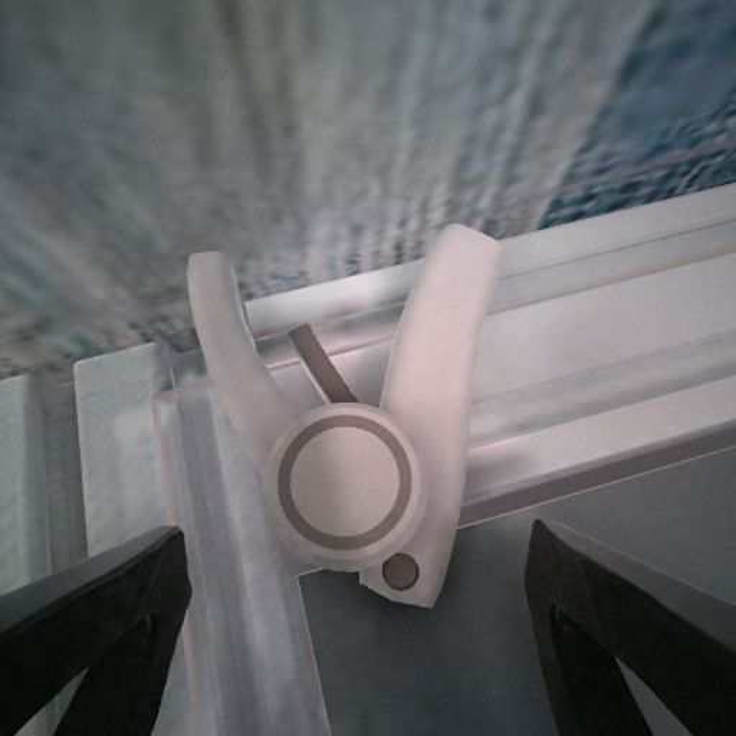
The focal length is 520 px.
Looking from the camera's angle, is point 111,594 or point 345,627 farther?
point 345,627

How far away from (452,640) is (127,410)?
0.273ft

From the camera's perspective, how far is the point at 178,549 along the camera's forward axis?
0.081 meters

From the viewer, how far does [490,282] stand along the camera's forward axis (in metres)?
0.099

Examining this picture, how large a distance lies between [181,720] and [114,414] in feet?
0.204

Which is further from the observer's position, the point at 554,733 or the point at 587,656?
the point at 554,733

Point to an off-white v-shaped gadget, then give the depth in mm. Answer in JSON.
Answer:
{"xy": [408, 457], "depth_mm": 80}

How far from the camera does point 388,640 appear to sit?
0.097m

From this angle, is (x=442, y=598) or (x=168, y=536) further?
(x=442, y=598)

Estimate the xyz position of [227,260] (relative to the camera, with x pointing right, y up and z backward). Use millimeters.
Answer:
(-27, 20, -99)

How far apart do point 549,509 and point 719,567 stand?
33 mm

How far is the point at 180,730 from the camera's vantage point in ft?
0.310

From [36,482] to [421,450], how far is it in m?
0.084

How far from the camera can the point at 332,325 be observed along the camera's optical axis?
0.133m

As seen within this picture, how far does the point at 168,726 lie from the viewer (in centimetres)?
9.5

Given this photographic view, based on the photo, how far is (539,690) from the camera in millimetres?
94

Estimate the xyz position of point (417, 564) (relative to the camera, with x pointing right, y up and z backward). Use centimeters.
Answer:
(0.8, -3.1, -8.2)

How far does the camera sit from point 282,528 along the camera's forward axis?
77mm
